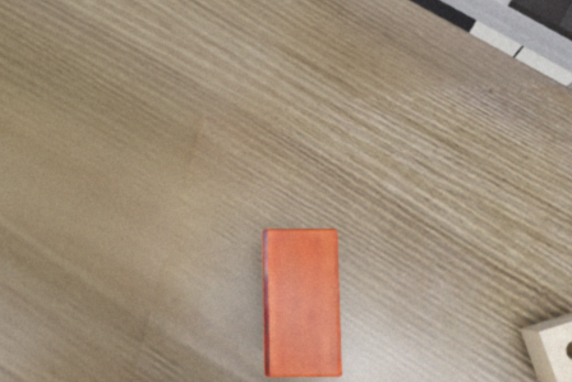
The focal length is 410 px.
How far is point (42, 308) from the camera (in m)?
0.223
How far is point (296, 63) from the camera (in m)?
0.236
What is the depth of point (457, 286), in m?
0.224
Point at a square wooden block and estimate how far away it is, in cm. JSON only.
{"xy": [561, 353], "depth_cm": 20.5}
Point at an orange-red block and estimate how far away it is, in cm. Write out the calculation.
Position in the image: (316, 297)
Opposite edges: (300, 228), (302, 376)
Apparent size = √((302 - 300)² + (376 - 228)²) = 148 px
Real size ≈ 5.9 cm
Depth = focal length × real size / apparent size = 410 × 5.9 / 148 = 16.3 cm
